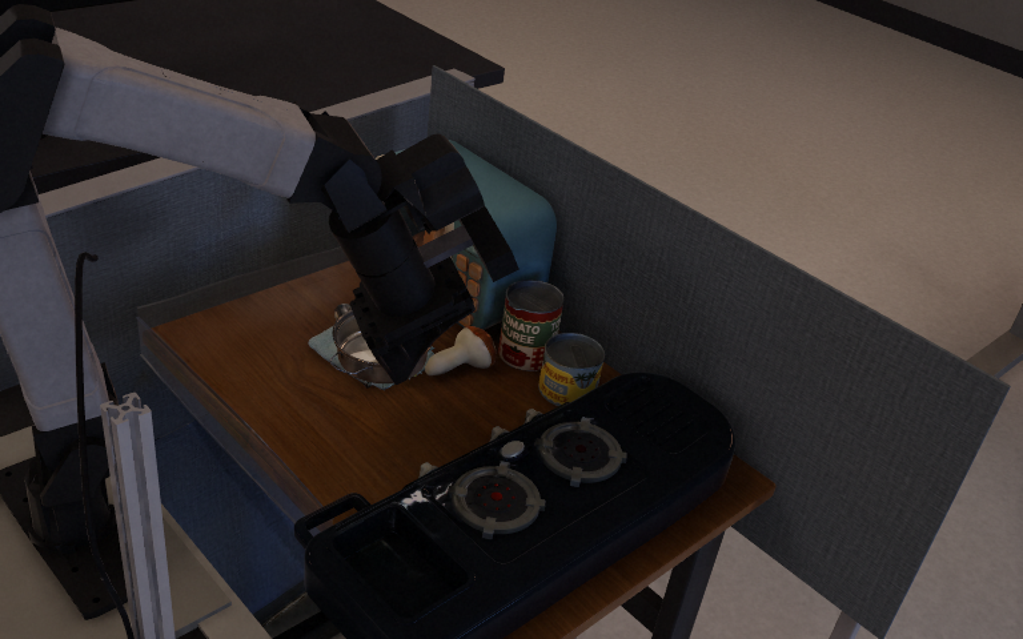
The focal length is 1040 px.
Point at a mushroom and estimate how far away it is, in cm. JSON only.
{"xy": [482, 345], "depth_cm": 114.4}
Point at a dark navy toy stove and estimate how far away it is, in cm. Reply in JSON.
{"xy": [597, 469], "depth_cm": 99.1}
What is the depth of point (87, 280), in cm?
110.7
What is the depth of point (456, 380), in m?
1.150
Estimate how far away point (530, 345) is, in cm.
115.6
